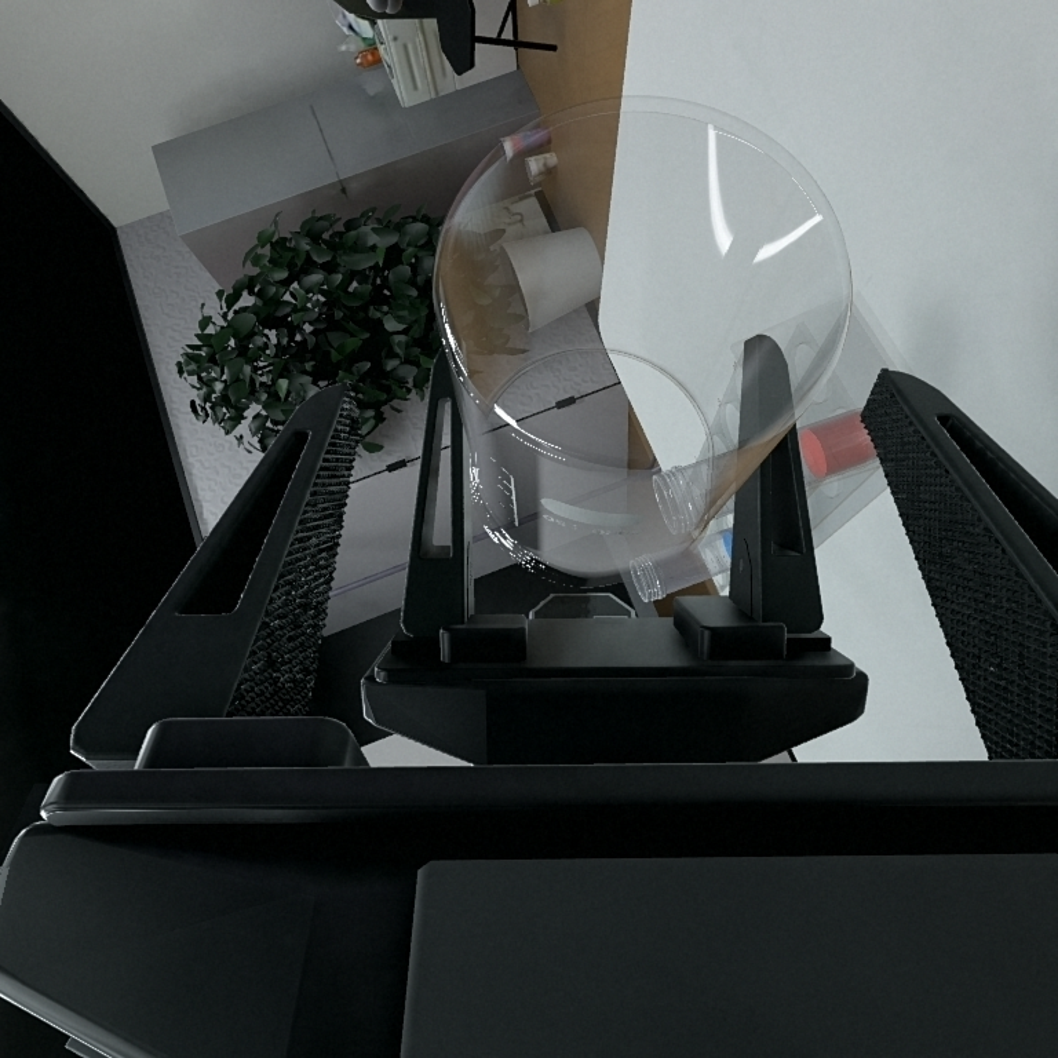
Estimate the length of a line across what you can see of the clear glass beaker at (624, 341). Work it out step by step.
Real size ≈ 6.5 cm
Endpoints: (450, 376), (852, 296)
Apparent size = √((852 − 450)² + (376 − 296)²) = 410 px
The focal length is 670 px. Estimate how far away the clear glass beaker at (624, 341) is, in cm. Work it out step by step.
Distance from the camera = focal length × real size ÷ apparent size = 670 × 6.5 ÷ 410 = 10.6 cm
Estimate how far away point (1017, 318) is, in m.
0.24
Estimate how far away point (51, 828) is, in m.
0.06
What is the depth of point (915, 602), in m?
0.37
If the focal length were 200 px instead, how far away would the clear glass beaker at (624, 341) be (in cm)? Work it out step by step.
Distance from the camera = focal length × real size ÷ apparent size = 200 × 6.5 ÷ 410 = 3.2 cm
